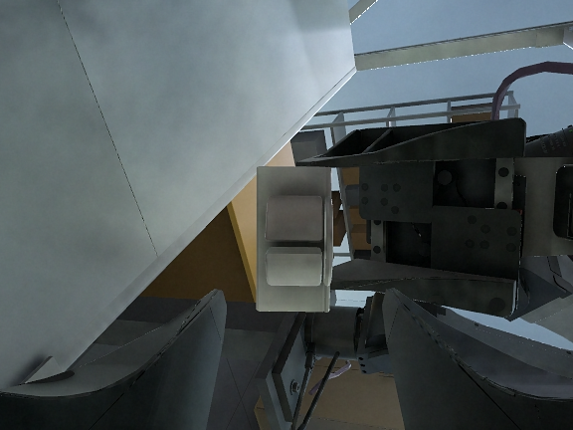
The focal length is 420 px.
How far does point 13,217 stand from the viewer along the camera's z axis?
0.197 metres

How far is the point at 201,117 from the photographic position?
339mm

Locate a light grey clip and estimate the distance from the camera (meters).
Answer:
(284,267), 0.162 meters

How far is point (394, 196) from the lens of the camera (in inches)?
10.89

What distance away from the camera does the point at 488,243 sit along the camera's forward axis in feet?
0.806

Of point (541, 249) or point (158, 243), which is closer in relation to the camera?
point (541, 249)

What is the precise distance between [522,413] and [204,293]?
176.8 cm

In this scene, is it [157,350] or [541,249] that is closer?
[157,350]

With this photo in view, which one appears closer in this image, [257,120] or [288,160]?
[257,120]

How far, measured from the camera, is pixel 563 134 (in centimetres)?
29.1

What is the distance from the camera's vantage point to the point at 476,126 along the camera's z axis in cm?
22.7

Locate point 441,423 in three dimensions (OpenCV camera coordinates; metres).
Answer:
(0.034, 0.046, 0.092)

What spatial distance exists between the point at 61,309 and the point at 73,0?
6.37 inches

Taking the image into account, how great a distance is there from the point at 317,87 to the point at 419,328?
1.846ft

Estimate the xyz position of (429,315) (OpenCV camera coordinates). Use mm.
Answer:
(38, 27, 112)

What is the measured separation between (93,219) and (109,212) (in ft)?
0.042

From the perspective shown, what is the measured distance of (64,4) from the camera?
0.224 metres

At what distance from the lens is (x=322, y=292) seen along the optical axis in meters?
0.177
